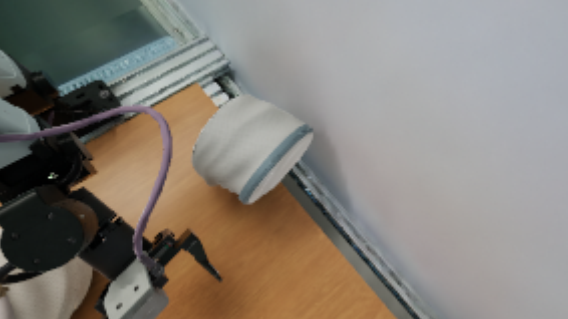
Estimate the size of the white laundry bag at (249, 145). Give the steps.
True span ≈ 14.4 cm
Endpoints: (223, 188), (275, 106)
Span in the image = √((275 − 223)² + (188 − 106)²) = 97 px
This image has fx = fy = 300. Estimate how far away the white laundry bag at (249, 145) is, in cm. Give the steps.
Depth = focal length × true span ÷ span in the image = 300 × 14.4 ÷ 97 = 44.5 cm
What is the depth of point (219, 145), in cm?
41.5
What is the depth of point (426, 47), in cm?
25.1
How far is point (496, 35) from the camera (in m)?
0.203
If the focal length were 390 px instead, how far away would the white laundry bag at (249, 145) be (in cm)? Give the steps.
Depth = focal length × true span ÷ span in the image = 390 × 14.4 ÷ 97 = 57.9 cm
